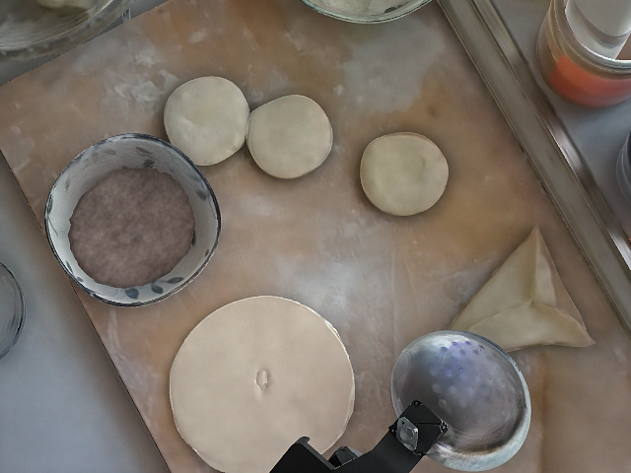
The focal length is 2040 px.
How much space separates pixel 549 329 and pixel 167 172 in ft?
0.92

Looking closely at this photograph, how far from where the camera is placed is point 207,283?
4.564 ft

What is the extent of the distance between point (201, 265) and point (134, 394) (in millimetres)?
106

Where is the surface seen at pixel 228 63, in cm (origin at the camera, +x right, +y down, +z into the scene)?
(-6.1, -12.1, 142.0)

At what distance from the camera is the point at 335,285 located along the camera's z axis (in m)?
1.39

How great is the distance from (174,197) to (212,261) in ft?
0.17

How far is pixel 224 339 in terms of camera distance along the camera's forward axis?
138.0cm

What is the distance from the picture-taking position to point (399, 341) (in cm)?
138.7

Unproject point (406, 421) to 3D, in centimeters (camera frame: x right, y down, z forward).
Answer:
(5.2, 10.6, 116.7)

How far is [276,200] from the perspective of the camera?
140.3cm

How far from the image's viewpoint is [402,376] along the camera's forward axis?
1.32 m

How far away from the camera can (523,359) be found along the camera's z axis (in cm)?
138.6

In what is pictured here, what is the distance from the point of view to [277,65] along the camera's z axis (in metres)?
1.42

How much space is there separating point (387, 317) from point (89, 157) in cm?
23.0

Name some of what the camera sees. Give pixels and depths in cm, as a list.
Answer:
- pale dough wrapper [283,380]: 137.6 cm
- white leaf patterned bowl [57,219]: 136.2 cm
- dough ball [391,173]: 139.0 cm
- brown filling [130,236]: 137.6 cm
